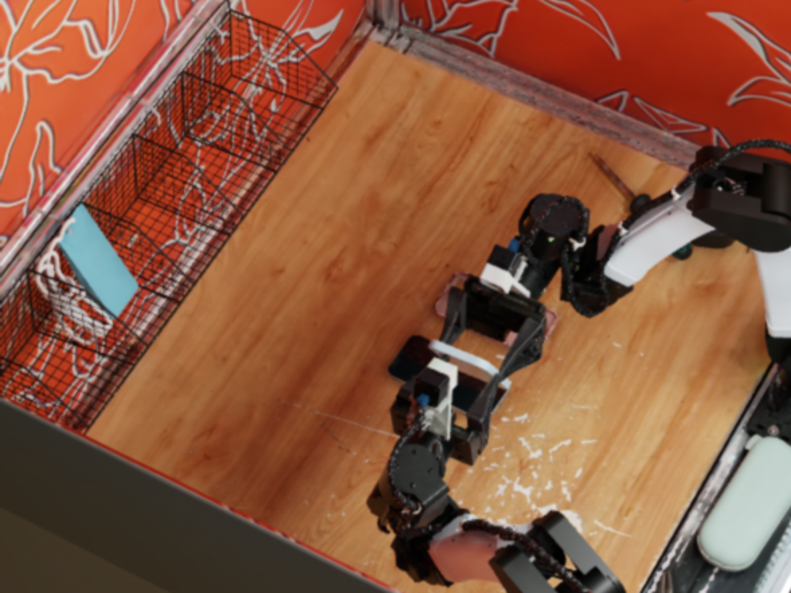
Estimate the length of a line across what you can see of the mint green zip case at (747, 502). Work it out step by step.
Real span ~ 7.7 cm
Opposite edges: (724, 489), (780, 520)
Span in the image = sqrt((780 - 724)**2 + (520 - 489)**2) = 64 px
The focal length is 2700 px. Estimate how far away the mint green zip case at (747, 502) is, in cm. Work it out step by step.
Distance = focal length * real span / span in the image = 2700 * 7.7 / 64 = 324.8 cm
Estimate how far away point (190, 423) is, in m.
3.360
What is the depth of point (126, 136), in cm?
313.7
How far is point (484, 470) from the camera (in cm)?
333.0
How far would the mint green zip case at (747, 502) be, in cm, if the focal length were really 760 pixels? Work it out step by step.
Distance = focal length * real span / span in the image = 760 * 7.7 / 64 = 91.4 cm
